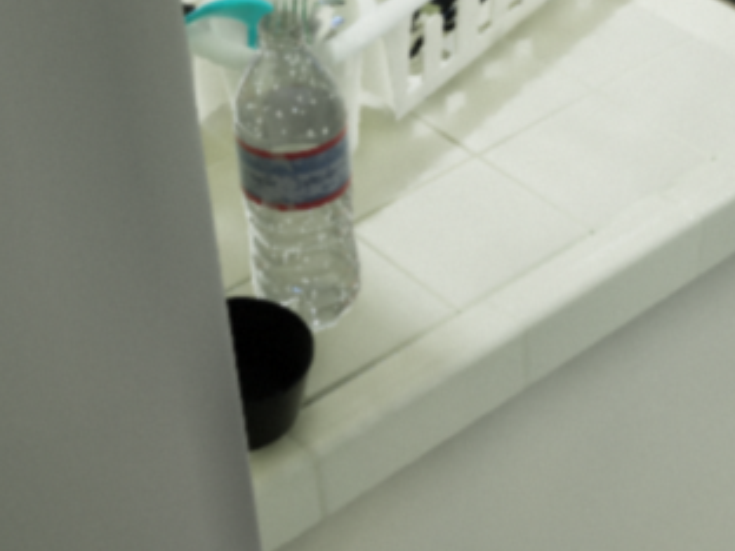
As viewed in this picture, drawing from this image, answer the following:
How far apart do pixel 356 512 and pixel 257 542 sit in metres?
0.302

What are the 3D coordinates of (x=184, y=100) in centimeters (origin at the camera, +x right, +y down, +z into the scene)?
(-6.0, -5.8, 55.8)

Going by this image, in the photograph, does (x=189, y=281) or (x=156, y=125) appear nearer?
(x=156, y=125)

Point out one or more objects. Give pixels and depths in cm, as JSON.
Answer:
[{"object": "clear plastic bottle", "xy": [319, 283], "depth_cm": 95.7}]

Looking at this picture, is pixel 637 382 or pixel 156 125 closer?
pixel 156 125

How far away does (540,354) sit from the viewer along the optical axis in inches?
39.48

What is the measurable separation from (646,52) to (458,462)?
342mm

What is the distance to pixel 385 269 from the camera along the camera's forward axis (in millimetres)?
1026

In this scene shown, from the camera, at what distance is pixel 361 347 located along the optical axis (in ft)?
3.199

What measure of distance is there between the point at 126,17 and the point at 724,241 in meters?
0.633

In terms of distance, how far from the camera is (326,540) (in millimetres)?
994

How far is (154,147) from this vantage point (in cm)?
56.0

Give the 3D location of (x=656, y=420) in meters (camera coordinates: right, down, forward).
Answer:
(0.202, 0.102, 1.183)

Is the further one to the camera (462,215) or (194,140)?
(462,215)

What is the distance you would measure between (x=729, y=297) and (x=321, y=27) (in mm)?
366

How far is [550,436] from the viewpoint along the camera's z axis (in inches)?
43.33

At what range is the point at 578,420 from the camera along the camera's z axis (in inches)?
43.85

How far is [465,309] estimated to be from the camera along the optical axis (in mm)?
995
